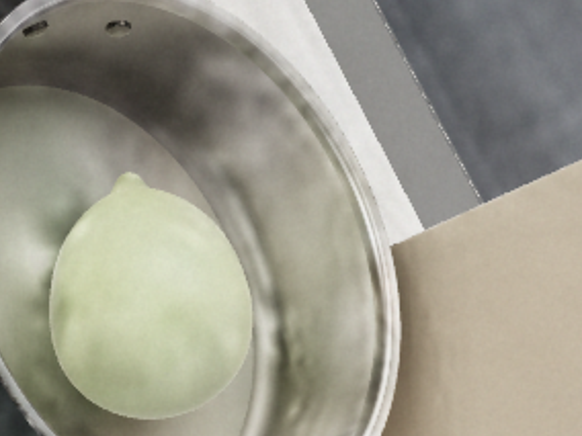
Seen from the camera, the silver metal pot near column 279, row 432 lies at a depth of 0.551 m.
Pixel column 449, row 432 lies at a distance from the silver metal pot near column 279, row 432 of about 0.035 m.
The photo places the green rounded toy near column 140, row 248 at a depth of 0.509 m.
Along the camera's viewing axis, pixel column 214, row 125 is 0.560 m out.
